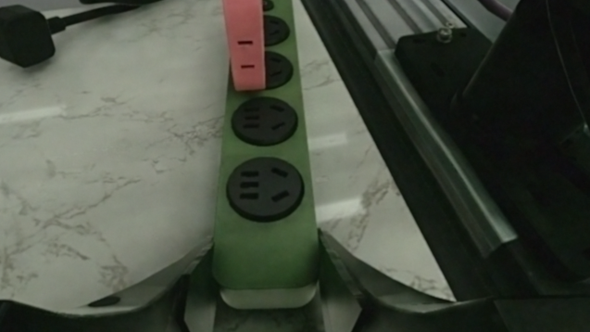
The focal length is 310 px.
Question: how far do I still have to push forward to be even with the black coiled cord at pixel (31, 43)
Answer: Roughly 6.2 inches.

Question: What's the horizontal offset of the black coiled cord at pixel (31, 43) from the tool tip in this view?
Answer: About 6.8 inches left.

Question: Should the end effector go left or right so it's aligned with the pink block at pixel (239, 9)?
Answer: left

Question: In the approach direction, what's the distance between the fingertips and the pink block at pixel (239, 9)?
Answer: It's 2.7 inches.

